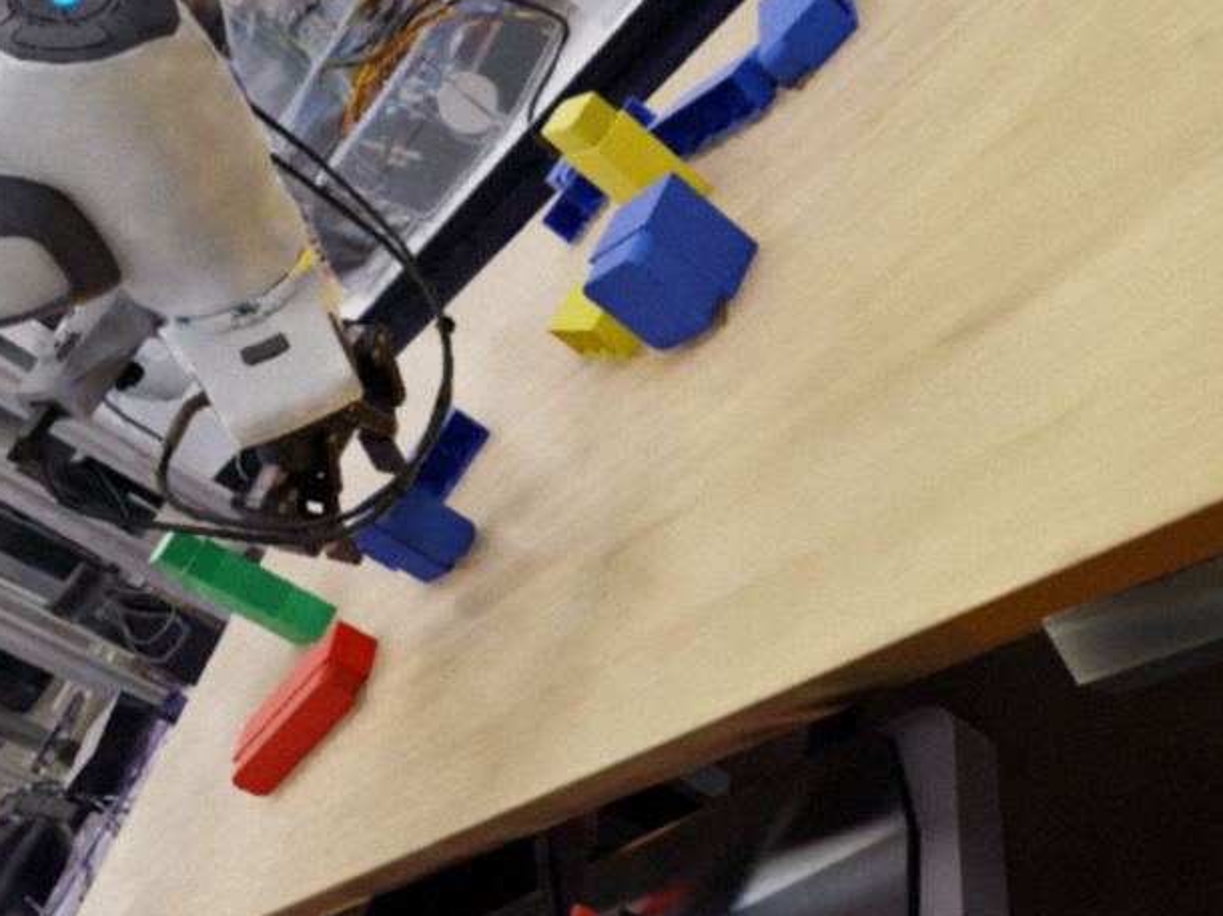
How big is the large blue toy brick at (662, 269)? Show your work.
Actual size: about 8.4 cm
Opposite edges: (620, 324), (713, 204)
Apparent size = sqrt((713 - 620)^2 + (324 - 204)^2) = 152 px
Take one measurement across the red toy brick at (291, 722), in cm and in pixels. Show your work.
Actual size: about 13.8 cm
Opposite edges: (236, 785), (370, 635)
Apparent size = sqrt((370 - 236)^2 + (785 - 635)^2) = 201 px
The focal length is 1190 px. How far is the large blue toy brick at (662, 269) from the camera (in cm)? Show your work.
Distance = focal length * actual size / apparent size = 1190 * 8.4 / 152 = 65.8 cm
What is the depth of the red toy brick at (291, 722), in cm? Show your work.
Distance = focal length * actual size / apparent size = 1190 * 13.8 / 201 = 81.7 cm
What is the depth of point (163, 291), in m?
0.535
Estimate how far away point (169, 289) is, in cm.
53.4
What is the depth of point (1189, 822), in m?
1.195
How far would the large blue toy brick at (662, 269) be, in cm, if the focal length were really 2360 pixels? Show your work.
Distance = focal length * actual size / apparent size = 2360 * 8.4 / 152 = 130.4 cm
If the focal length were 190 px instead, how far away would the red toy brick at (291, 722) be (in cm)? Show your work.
Distance = focal length * actual size / apparent size = 190 * 13.8 / 201 = 13.0 cm
